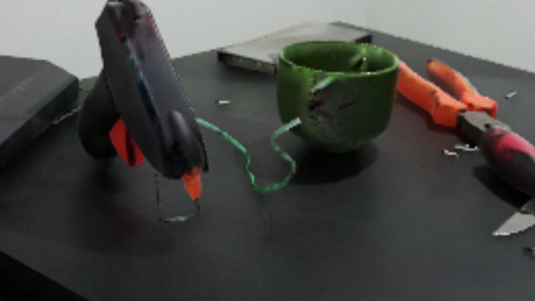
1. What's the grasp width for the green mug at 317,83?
9.0 centimeters.
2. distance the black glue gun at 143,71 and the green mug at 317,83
14.9 centimeters.
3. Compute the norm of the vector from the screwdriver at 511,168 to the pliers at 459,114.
13.1 centimeters.
